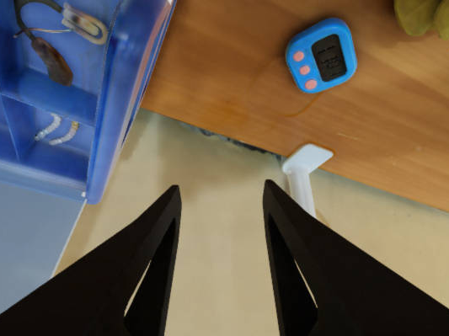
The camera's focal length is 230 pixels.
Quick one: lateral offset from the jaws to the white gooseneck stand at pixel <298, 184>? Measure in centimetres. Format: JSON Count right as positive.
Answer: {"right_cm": 12.0}
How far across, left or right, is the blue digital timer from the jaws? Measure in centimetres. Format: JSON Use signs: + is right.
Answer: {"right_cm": 9.1}
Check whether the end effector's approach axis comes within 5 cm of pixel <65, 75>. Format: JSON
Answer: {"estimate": false}
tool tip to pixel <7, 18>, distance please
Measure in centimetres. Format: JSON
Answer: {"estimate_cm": 13.2}
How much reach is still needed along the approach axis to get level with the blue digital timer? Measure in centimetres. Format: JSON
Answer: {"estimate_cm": 17.4}
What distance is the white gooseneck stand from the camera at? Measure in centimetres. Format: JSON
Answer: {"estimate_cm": 37.4}
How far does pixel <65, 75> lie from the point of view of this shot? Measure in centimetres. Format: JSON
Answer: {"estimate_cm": 14.3}
